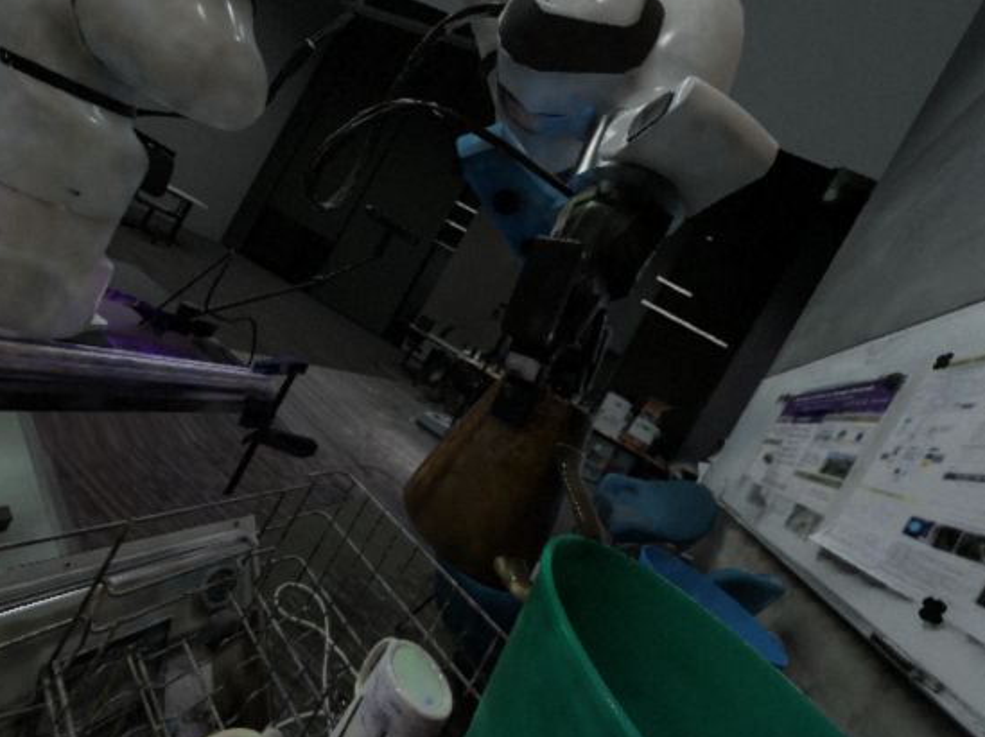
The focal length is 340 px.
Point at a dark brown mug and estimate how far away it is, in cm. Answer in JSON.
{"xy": [456, 495], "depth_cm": 18.9}
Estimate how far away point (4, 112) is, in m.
0.300
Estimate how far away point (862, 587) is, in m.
1.093
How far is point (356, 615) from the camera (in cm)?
114.7
